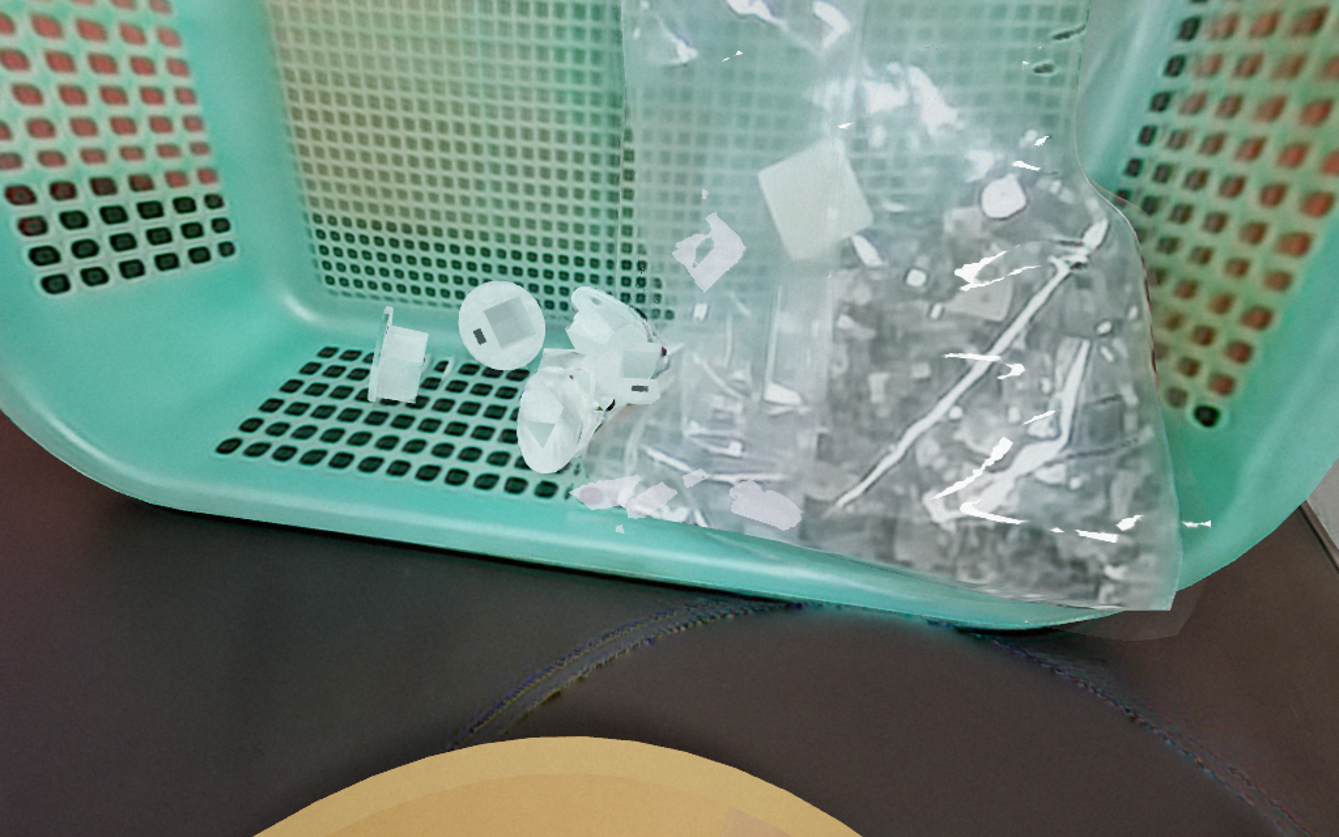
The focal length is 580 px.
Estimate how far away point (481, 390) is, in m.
0.236
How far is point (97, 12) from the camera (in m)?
0.188
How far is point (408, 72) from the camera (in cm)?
22.8
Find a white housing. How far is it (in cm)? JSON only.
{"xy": [543, 424], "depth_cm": 21.3}
